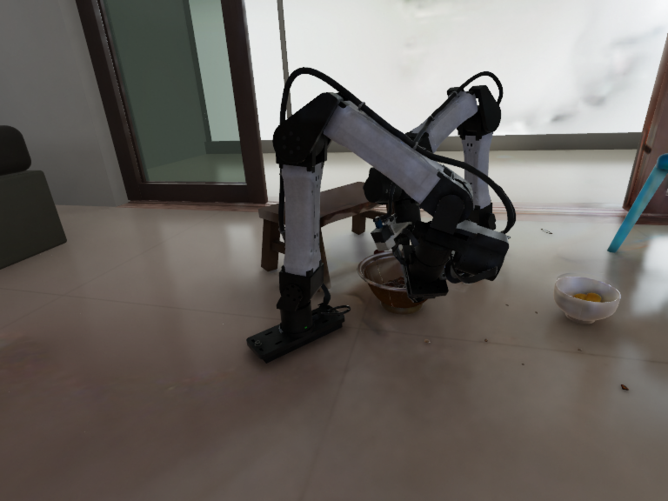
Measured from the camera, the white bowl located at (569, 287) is 807 millimetres away.
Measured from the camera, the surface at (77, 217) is 1684 millimetres away.
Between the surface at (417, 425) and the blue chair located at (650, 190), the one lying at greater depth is the blue chair located at (650, 190).
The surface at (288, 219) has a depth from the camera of 628 millimetres.
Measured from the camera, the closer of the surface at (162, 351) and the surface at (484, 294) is the surface at (162, 351).
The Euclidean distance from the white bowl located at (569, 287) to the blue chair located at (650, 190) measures 449 millimetres.
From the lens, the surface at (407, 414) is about 558 millimetres away.
